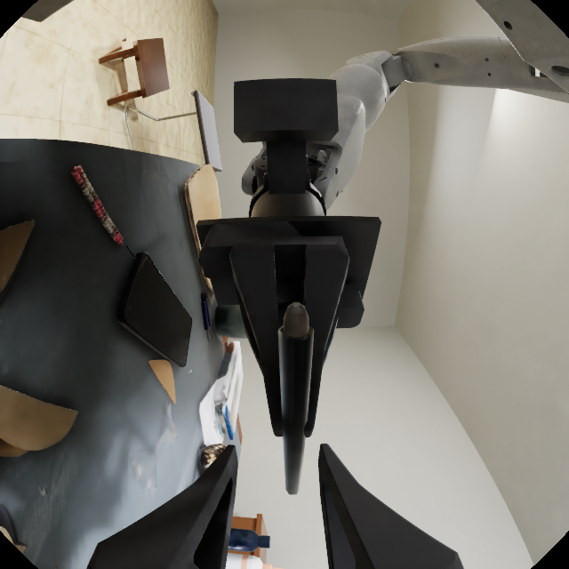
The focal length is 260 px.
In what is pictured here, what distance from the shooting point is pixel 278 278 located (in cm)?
16.2

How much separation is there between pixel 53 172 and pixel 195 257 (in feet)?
0.999

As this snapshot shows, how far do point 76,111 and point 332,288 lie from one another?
1487 mm

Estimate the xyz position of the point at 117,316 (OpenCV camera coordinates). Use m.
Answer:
(-0.148, 0.028, 0.196)

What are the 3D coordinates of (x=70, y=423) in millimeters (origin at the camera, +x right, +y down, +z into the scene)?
(-146, 95, 116)

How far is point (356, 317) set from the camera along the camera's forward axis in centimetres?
15.5

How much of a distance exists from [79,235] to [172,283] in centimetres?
18.0

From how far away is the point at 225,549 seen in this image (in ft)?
0.200

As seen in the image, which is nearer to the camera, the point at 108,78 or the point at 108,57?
the point at 108,57

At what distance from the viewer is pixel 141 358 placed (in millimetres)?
238

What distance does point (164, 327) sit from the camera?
0.917 ft

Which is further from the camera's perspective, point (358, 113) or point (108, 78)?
point (108, 78)

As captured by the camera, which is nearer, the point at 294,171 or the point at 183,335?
the point at 294,171

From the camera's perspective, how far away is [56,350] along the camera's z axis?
0.122 m

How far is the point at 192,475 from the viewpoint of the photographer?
319 millimetres

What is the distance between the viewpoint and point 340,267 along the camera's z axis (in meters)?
0.110

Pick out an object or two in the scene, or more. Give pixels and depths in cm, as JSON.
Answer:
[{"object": "black phone", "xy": [164, 330], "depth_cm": 27.9}, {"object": "dark pencil", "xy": [299, 365], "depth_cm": 6.5}]

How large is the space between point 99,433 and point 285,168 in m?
0.239
